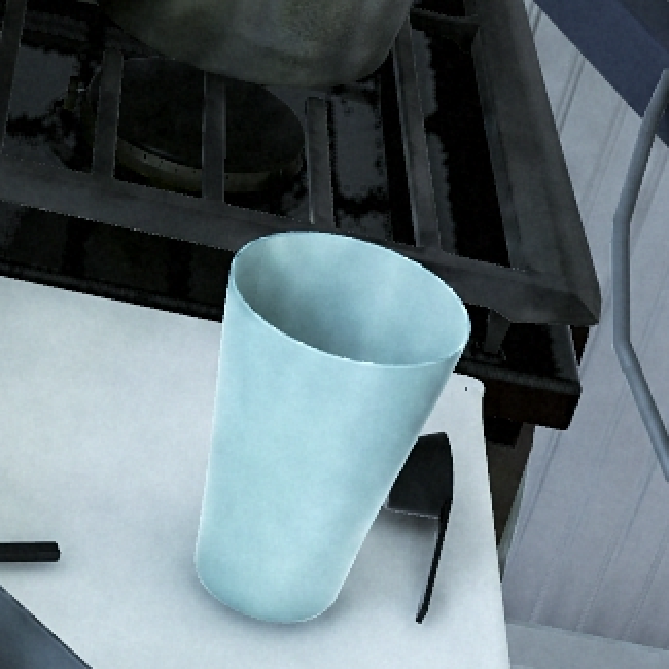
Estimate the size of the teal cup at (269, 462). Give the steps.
Actual span ≈ 14.4 cm
Edge pixels: (206, 588), (378, 245)
Span in pixels = √((378 − 206)² + (588 − 245)²) = 384 px
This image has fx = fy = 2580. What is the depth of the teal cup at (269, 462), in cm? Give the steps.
Depth = focal length × actual span / span in pixels = 2580 × 14.4 / 384 = 96.8 cm
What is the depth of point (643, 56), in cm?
66.5
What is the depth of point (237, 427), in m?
0.93
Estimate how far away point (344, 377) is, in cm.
89.3
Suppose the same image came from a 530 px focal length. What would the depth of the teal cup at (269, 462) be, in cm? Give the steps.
Depth = focal length × actual span / span in pixels = 530 × 14.4 / 384 = 19.9 cm
